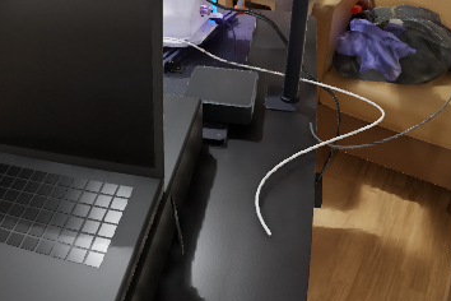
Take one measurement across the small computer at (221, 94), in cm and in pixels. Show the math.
True size ≈ 12.0 cm
Endpoints: (184, 90), (254, 98)
Size in pixels = √((254 − 184)² + (98 − 90)²) = 70 px
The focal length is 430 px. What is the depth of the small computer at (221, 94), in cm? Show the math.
Depth = focal length × true size ÷ size in pixels = 430 × 12.0 ÷ 70 = 73.7 cm
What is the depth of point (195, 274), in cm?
49.7
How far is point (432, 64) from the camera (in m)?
1.345
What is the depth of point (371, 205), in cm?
150.4
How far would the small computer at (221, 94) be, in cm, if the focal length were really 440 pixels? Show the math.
Depth = focal length × true size ÷ size in pixels = 440 × 12.0 ÷ 70 = 75.4 cm
